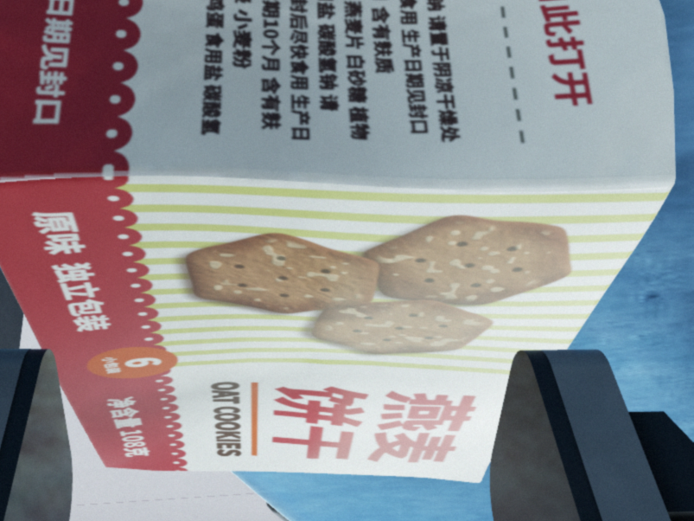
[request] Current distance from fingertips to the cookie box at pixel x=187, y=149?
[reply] 6.1 centimeters
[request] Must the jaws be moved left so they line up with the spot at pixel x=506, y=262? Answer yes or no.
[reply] No
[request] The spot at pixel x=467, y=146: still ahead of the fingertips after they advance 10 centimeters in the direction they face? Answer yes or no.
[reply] No
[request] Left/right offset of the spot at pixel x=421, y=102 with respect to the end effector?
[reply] 2.1 centimeters right
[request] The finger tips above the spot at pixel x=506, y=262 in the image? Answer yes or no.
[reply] No
